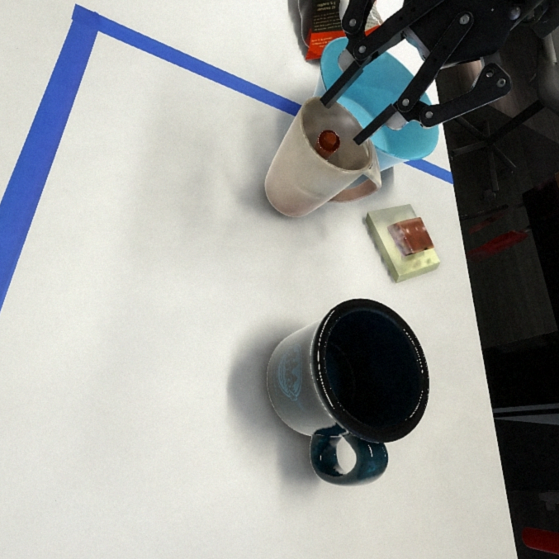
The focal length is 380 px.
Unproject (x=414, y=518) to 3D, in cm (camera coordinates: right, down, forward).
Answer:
(12.5, 22.2, 34.5)

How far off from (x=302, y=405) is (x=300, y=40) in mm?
497

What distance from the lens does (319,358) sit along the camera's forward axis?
0.253m

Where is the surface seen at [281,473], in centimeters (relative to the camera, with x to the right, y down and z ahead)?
(0.2, 16.1, 30.6)

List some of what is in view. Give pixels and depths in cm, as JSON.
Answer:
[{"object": "dark mug", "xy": [363, 346], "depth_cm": 33.7}]

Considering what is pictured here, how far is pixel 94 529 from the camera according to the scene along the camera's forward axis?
23.9cm

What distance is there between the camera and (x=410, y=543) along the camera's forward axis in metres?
0.335

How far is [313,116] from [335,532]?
1.205ft

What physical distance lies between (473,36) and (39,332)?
0.365 m

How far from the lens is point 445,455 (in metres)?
0.387

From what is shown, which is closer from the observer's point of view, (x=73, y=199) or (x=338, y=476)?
(x=338, y=476)

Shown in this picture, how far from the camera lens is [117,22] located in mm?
401

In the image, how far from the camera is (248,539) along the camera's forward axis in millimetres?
277

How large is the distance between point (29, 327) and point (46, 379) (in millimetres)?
40

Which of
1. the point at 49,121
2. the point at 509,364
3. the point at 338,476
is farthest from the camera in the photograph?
the point at 509,364

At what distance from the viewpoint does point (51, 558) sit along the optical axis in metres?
0.224

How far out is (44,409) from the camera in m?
0.250

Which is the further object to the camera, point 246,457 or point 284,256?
point 284,256
